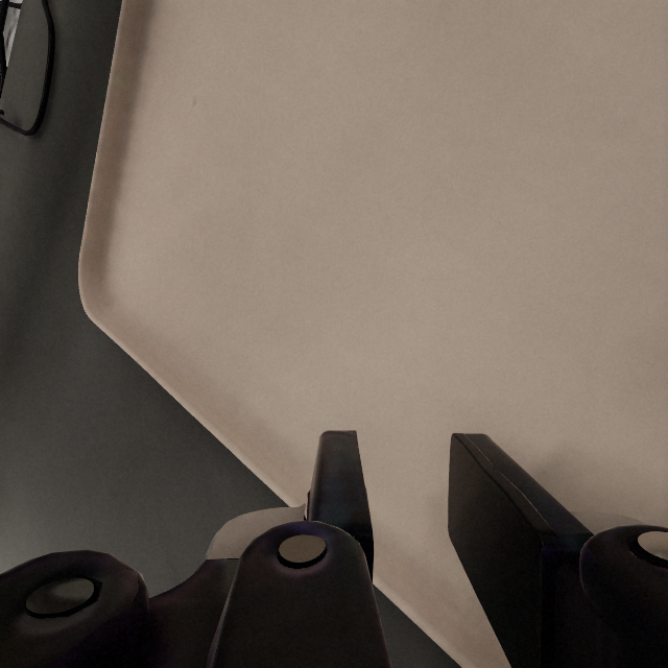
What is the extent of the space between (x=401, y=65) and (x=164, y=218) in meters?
0.149

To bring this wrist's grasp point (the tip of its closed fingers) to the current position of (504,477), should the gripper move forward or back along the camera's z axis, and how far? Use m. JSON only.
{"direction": "back", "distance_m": 0.023}

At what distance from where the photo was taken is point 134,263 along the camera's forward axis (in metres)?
0.251

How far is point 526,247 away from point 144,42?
0.804 feet

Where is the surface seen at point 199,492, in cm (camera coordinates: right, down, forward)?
(-7.0, 8.3, 22.0)

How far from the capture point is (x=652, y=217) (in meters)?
0.102

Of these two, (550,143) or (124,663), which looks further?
(550,143)

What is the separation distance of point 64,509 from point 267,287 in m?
0.277

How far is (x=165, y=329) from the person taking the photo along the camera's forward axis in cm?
23.2

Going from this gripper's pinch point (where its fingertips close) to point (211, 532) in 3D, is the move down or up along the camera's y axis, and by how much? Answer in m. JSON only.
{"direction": "down", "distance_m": 0.073}

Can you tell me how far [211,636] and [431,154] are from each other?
13.7 cm

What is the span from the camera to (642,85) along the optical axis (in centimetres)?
10.3

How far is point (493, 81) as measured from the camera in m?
0.124

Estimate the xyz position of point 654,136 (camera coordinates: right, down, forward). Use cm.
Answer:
(7.7, -4.8, 10.1)

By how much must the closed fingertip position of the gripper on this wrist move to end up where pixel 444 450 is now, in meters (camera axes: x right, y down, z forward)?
(0.022, 0.008, 0.051)

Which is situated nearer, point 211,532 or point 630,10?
point 630,10

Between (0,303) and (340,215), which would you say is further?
(0,303)

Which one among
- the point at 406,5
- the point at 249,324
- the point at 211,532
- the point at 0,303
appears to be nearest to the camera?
the point at 406,5

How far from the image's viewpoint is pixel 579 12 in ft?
0.362

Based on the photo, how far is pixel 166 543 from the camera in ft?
0.787

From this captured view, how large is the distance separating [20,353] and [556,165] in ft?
1.441

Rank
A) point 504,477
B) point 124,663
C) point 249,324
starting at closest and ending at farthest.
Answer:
point 124,663, point 504,477, point 249,324

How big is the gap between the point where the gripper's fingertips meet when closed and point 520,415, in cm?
5.5

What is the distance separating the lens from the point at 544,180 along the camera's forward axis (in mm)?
116

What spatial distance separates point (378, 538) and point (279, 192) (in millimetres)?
140

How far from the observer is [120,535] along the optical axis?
0.892 feet

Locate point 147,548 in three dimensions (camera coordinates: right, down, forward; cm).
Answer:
(-11.2, 12.9, 25.2)
